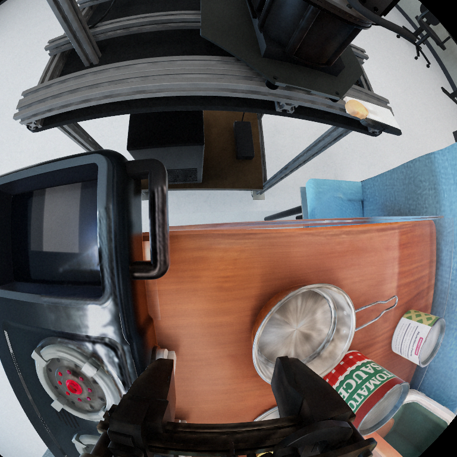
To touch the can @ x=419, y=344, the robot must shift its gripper 23.0 cm right, 5.0 cm down and 3.8 cm forward.
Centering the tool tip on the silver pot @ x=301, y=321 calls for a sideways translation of 7.5 cm right.
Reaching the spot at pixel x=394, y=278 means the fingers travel 20.9 cm right, 2.5 cm up and 8.5 cm forward.
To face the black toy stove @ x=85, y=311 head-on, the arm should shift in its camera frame up.
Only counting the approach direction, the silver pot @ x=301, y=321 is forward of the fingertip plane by 7.5 cm.
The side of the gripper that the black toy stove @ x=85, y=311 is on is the left.
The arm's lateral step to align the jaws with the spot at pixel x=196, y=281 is 1.9 cm left.
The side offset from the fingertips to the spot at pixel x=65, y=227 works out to 13.1 cm left.
